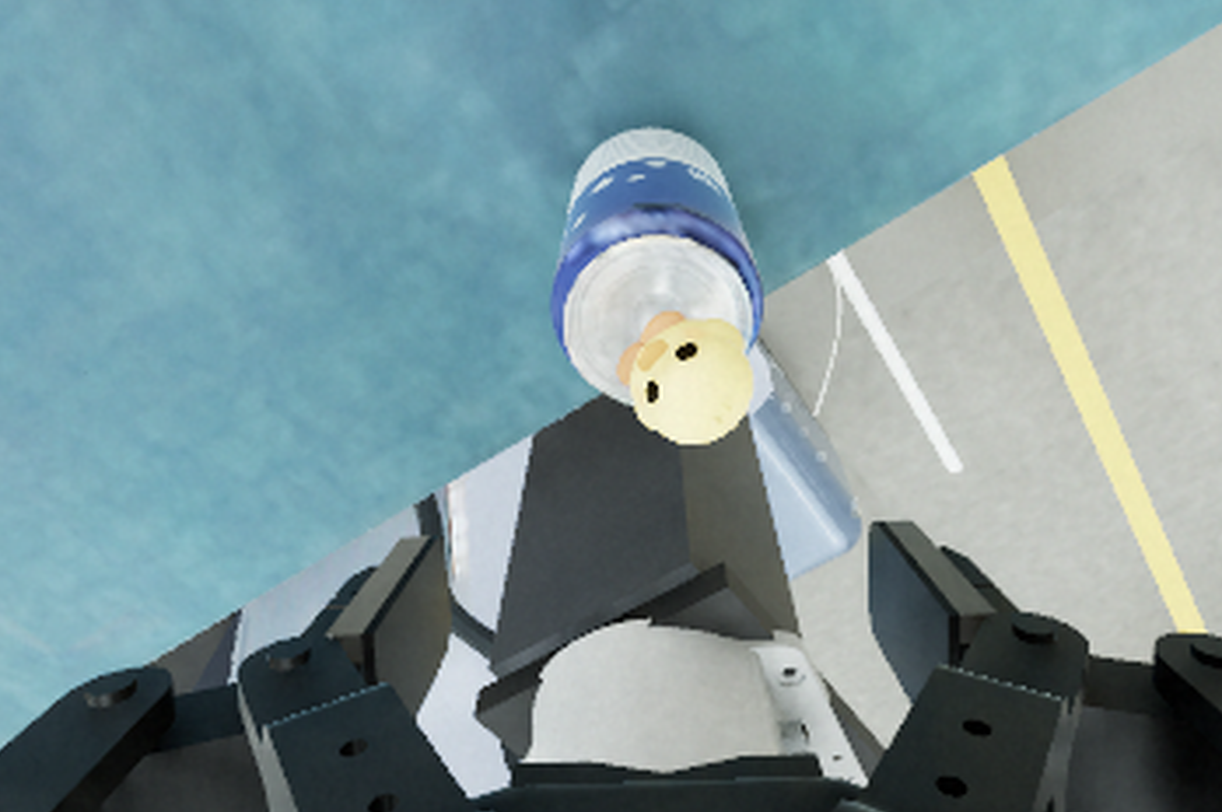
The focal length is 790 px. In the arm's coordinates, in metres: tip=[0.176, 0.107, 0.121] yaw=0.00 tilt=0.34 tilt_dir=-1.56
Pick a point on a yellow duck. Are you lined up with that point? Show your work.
Yellow duck: pixel (674, 358)
Spot straight below the gripper: (649, 372)
Offset right in the picture ≈ 0.007 m
Offset up in the picture ≈ 0.005 m
Picture right, in the arm's axes = (cos(yaw), sin(yaw)) = (cos(0.00), sin(0.00)) = (1.000, 0.000)
Picture up, in the arm's axes = (-sin(yaw), cos(yaw)) = (0.000, 1.000)
Move = offset right × picture right + offset up × picture up = 0.007 × (1.000, 0.000) + 0.005 × (0.000, 1.000) = (0.007, 0.005) m
New position = tip + move = (0.176, 0.107) + (0.007, 0.005) = (0.183, 0.112) m
Distance to move = √(0.007² + 0.005²) = 0.009 m
Lined up (within 0.02 m)? 0.009 < 0.02, so yes
